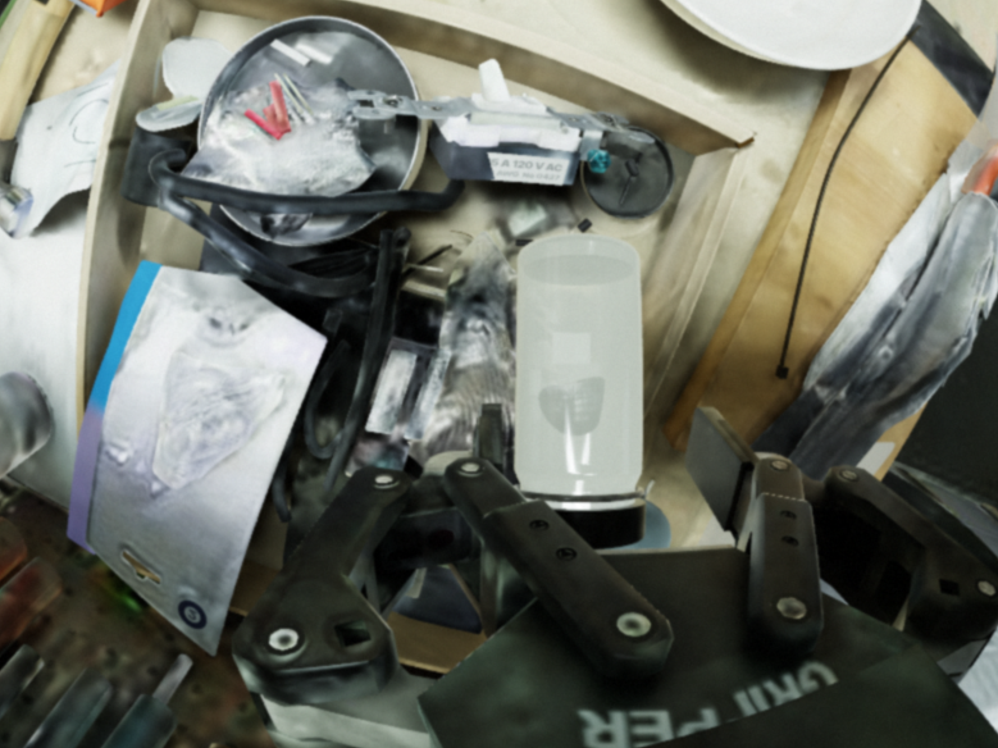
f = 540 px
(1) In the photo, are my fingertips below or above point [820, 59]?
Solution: below
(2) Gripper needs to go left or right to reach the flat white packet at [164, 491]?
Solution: left
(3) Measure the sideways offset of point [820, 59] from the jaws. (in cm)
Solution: right: 9.4 cm
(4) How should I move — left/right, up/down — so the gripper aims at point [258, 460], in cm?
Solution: left: 12.3 cm and down: 2.4 cm
